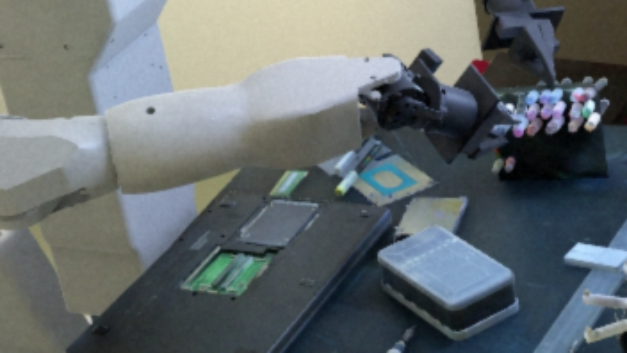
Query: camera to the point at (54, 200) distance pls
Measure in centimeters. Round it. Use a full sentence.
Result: From the lens, the point at (54, 200) is about 175 centimetres away.
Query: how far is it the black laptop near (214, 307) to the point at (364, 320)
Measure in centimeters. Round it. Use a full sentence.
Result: The distance from the black laptop near (214, 307) to the point at (364, 320) is 18 centimetres.
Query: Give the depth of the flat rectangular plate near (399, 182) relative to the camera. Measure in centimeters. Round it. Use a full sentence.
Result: The photo places the flat rectangular plate near (399, 182) at a depth of 215 centimetres.
